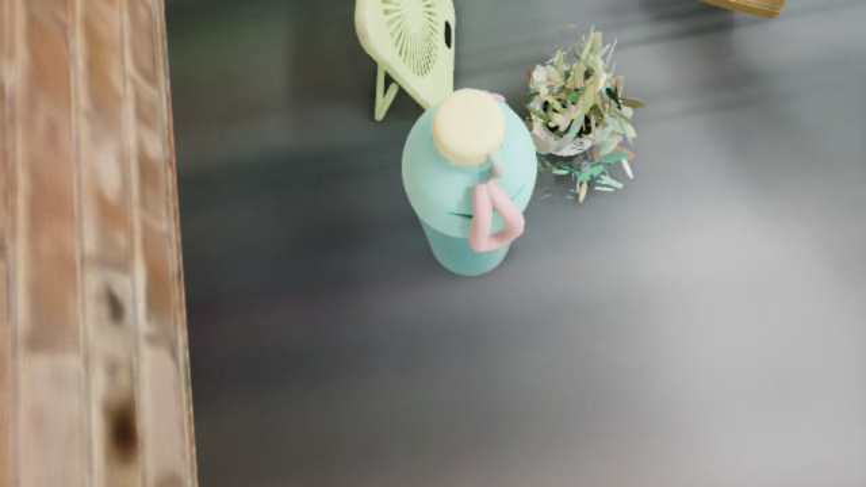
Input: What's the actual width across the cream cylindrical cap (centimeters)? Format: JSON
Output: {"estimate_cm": 3.3}
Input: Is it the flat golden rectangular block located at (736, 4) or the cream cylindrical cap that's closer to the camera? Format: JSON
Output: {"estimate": "cream cylindrical cap"}
